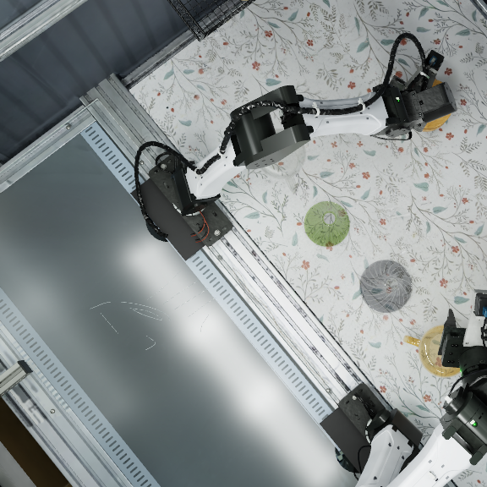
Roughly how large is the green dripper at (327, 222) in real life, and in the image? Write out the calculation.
True span: about 9.4 cm
Endpoints: (327, 201), (327, 246)
Span in the image = 246 - 201 = 45 px
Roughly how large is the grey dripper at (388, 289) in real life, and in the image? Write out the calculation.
True span: about 10.9 cm
Endpoints: (367, 267), (404, 305)
Span in the image = sqrt((404 - 367)^2 + (305 - 267)^2) = 53 px
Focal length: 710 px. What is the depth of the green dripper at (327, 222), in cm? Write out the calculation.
Depth = focal length * true span / span in the image = 710 * 9.4 / 45 = 148.3 cm
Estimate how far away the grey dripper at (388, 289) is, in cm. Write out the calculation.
Depth = focal length * true span / span in the image = 710 * 10.9 / 53 = 146.0 cm
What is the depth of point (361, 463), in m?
1.417
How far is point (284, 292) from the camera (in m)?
1.464
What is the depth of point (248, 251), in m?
1.460
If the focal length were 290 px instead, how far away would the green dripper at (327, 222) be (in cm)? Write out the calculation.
Depth = focal length * true span / span in the image = 290 * 9.4 / 45 = 60.6 cm
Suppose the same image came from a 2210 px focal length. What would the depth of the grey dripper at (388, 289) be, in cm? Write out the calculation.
Depth = focal length * true span / span in the image = 2210 * 10.9 / 53 = 454.5 cm
